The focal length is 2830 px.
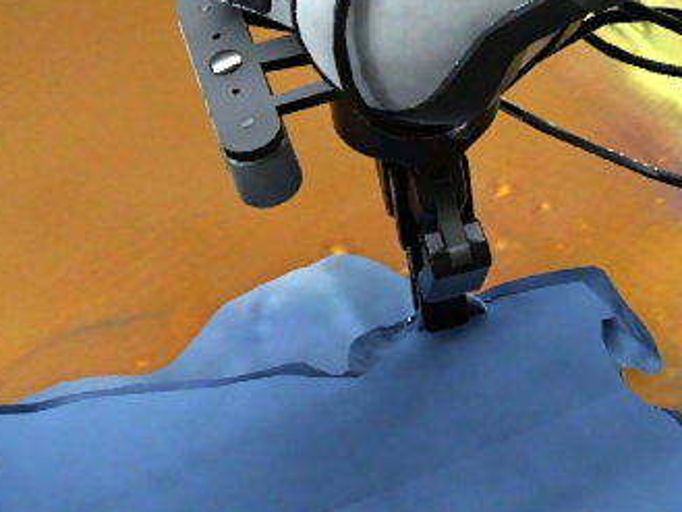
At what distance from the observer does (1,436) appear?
1.30 meters

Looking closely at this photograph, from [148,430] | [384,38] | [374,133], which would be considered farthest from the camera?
[148,430]

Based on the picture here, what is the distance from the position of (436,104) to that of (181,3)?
245 millimetres

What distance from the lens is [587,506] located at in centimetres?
125.0

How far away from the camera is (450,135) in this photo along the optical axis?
117.4 centimetres

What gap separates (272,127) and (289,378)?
0.612ft

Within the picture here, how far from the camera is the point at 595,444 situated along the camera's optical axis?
1.28 metres

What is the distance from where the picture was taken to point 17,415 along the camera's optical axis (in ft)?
4.30

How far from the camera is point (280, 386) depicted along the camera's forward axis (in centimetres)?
131.9

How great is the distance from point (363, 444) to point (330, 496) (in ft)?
0.11

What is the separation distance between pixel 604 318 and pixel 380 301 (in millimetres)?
120

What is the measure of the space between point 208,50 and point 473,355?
20.7cm

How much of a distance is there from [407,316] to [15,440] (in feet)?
0.67

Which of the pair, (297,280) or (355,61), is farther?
(297,280)

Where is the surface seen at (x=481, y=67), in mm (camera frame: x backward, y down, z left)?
(-1010, -67, -50)

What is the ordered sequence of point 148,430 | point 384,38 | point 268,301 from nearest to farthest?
point 384,38 → point 148,430 → point 268,301

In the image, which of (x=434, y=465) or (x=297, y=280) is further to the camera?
(x=297, y=280)

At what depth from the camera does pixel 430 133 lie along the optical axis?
3.489ft

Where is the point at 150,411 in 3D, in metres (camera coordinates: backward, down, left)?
(-1.311, 0.072, 0.088)

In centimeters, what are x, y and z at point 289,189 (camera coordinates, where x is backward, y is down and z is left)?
(-118.2, -2.8, 2.2)

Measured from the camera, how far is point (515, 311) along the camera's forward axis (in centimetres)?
133.4

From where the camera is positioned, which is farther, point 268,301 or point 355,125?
point 268,301

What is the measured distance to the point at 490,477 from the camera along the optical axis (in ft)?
4.17
